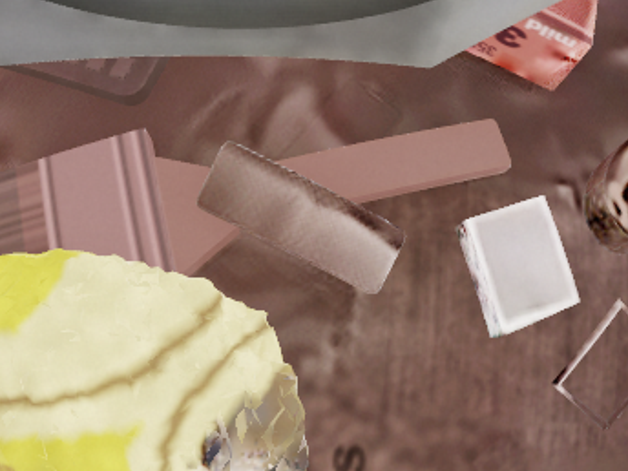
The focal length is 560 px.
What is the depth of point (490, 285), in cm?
18.4
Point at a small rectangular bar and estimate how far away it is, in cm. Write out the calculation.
Pixel: (276, 214)
Edges: (209, 171), (392, 263)
Span in the image = √((392 − 209)² + (263 − 171)²) = 205 px
Actual span ≈ 7.0 cm
Depth = focal length × actual span / span in the image = 560 × 7.0 / 205 = 19.1 cm
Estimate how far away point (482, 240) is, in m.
0.186
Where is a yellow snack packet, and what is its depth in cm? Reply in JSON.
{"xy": [61, 404], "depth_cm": 14.5}
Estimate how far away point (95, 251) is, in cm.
19.8
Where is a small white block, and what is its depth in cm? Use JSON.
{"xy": [544, 283], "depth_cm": 18.1}
